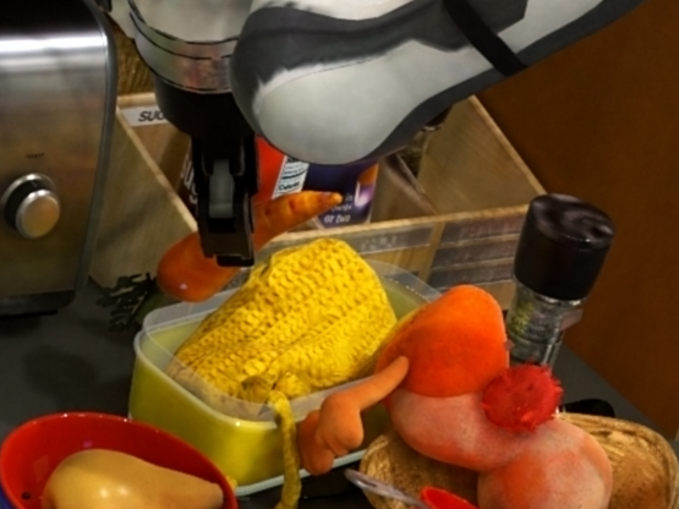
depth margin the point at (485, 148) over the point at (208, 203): 51 cm
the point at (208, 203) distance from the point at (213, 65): 11 cm
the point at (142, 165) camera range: 253 cm
